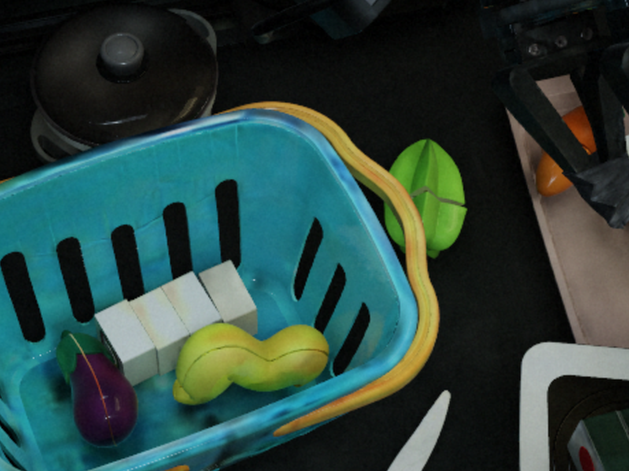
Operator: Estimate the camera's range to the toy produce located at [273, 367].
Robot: 82.8 centimeters
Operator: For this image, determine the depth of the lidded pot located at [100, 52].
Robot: 87.4 centimeters
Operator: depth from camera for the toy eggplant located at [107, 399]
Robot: 80.4 centimeters
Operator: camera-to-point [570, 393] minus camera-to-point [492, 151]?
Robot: -13.1 centimeters
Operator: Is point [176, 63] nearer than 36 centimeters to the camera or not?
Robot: Nope
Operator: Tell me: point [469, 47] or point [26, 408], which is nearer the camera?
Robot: Point [26, 408]
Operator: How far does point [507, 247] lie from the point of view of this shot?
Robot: 92.0 centimeters
